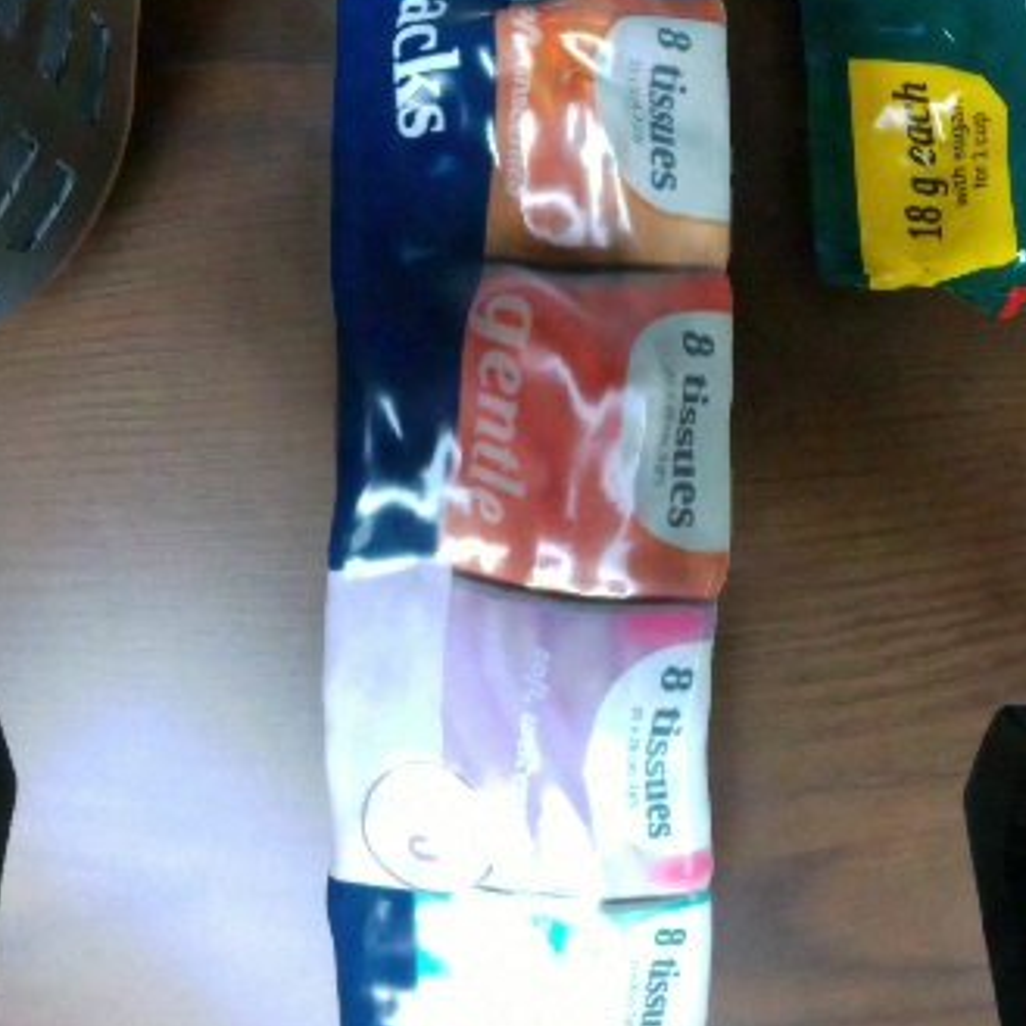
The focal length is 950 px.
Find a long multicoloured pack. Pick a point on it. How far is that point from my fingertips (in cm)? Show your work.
Where the fingertips would meet: at (497, 792), depth: about 9.3 cm
Long multicoloured pack: at (481, 441), depth: about 15.0 cm
Ahead = object depth - fingertip depth = 15.0 - 9.3 = 5.7 cm
Right of the fingertips: about -0.4 cm
Down from the fingertips: about -3.7 cm
Straight-line distance = sqrt(ahead^2 + right^2 + down^2) = sqrt(5.7^2 + (-0.4)^2 + (-3.7)^2) = 6.8 cm
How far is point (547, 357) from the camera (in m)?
0.143
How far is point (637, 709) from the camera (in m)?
0.150
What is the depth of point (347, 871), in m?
0.158
